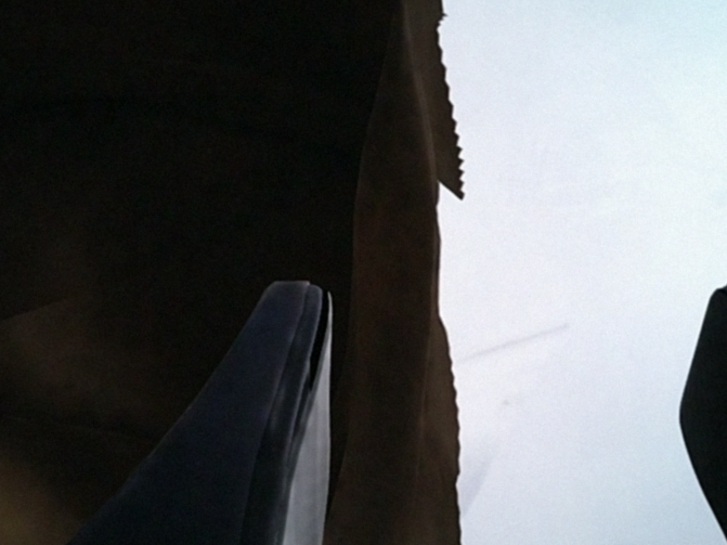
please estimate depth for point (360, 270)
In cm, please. 21.9 cm
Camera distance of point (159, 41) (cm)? 33.1 cm
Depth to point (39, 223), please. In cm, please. 38.7 cm
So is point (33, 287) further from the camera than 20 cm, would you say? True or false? true
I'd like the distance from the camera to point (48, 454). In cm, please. 26.1 cm
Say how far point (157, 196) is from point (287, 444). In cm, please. 34.9 cm
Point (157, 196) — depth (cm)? 39.3 cm
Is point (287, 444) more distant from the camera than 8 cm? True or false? false
